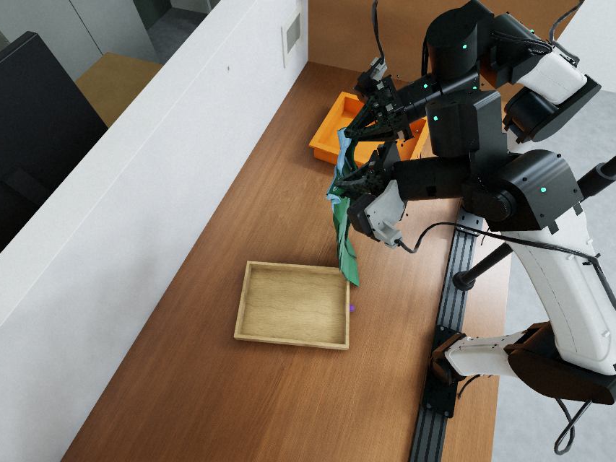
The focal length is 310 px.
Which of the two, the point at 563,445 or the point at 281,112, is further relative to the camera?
the point at 563,445

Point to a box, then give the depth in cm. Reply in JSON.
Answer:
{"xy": [305, 308], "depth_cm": 85.3}

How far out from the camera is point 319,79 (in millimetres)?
1316

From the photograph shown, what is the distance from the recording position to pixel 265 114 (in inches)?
44.77

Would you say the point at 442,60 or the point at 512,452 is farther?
the point at 512,452

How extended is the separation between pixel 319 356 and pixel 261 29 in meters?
0.95

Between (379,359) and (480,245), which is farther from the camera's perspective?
(480,245)

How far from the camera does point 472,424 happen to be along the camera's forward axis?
0.73 meters

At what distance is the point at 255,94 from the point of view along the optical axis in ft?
3.33

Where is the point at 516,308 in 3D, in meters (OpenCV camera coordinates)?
(1.050, 0.392, 1.617)

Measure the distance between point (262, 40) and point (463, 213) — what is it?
2.667 ft

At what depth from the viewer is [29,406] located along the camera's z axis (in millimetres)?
558

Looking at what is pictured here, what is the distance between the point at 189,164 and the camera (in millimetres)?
793

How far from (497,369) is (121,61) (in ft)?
5.98

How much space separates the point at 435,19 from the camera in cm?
40.5

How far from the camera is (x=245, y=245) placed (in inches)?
37.34

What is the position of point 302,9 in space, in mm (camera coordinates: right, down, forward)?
(-25, -815, 1133)

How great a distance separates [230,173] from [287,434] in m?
0.77
